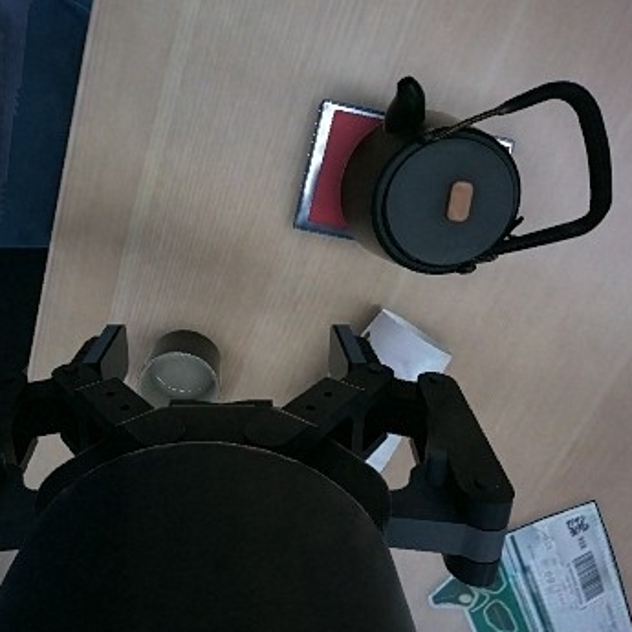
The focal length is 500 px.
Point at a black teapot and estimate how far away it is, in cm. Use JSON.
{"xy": [363, 195], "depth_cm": 27.4}
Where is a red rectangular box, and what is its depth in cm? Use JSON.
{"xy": [345, 123], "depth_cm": 30.4}
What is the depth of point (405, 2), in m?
0.29
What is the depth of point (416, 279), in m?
0.35
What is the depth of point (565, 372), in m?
0.38
